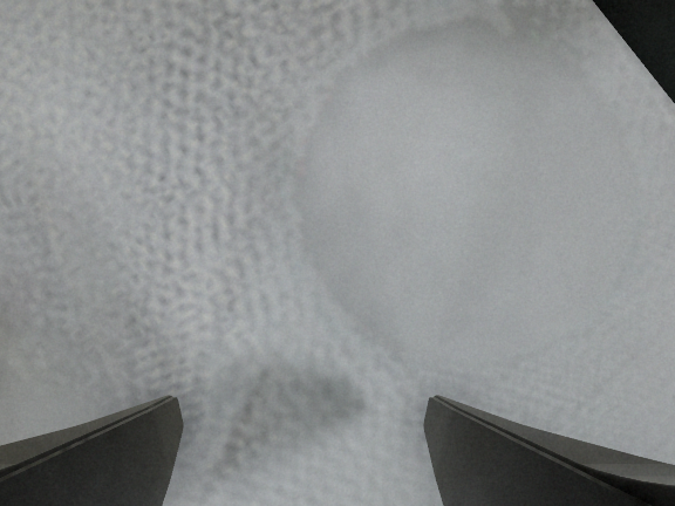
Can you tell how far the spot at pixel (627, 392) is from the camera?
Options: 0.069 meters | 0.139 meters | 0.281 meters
0.139 meters
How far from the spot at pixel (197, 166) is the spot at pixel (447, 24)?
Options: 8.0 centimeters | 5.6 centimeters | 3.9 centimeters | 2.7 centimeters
8.0 centimeters
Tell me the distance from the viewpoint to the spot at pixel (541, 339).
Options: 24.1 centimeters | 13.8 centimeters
13.8 centimeters
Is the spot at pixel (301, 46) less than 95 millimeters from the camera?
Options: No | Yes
No
